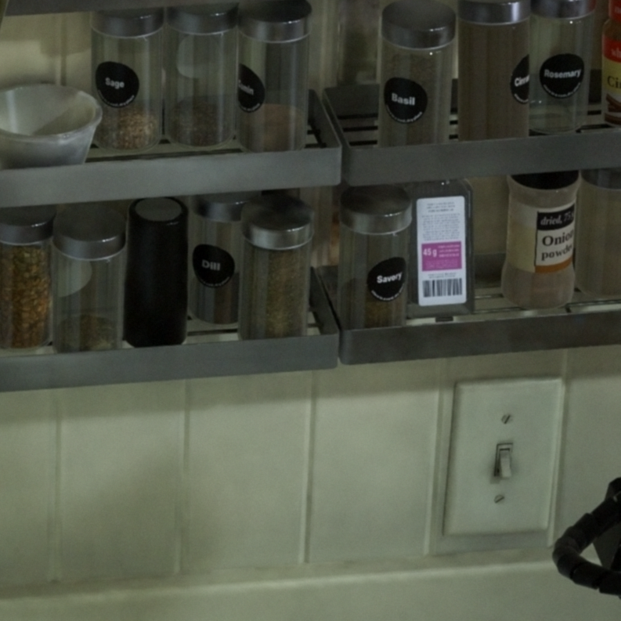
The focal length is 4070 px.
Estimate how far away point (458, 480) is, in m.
2.663
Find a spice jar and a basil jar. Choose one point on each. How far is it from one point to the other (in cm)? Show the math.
Spice jar: pixel (547, 253), depth ≈ 253.7 cm
Basil jar: pixel (429, 85), depth ≈ 242.7 cm
Offset in the image plane ≈ 13.0 cm
Depth offset = 253.7 - 242.7 = 11.0 cm
Straight-line distance = sqrt(offset in the image plane^2 + depth offset^2) = sqrt(13.0^2 + 11.0^2) = 17.0 cm
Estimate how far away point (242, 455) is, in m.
2.631
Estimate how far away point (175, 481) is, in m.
2.632
